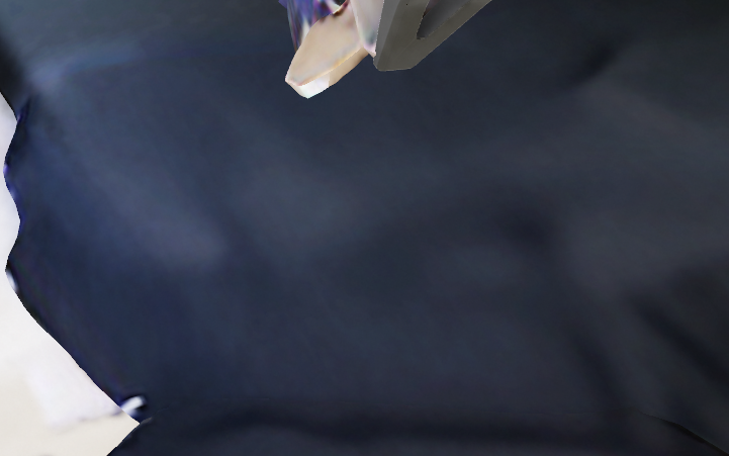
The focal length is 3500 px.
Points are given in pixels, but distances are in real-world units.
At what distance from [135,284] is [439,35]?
5.67 inches

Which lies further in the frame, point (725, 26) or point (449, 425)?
point (725, 26)

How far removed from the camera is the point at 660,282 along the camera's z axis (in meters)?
1.106

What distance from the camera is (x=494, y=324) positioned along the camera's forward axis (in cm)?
110.1

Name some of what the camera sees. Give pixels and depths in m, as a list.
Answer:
- irregular beige scrap [319, 44]: 1.042 m

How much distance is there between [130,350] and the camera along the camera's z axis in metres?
1.107

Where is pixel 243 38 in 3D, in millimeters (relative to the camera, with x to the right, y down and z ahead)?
(-40, -62, 1153)

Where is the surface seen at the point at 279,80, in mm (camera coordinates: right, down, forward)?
(-28, -48, 1142)

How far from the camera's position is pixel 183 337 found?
1106 millimetres

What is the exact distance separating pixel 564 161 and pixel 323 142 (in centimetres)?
7.8

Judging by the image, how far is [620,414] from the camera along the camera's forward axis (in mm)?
1085

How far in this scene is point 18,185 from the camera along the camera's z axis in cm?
114.0

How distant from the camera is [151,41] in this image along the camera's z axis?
1155 millimetres

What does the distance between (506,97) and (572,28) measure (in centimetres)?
3.7

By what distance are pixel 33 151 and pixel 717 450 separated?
0.800 ft

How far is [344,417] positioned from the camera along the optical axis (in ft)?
3.561

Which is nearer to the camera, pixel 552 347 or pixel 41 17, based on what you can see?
pixel 552 347
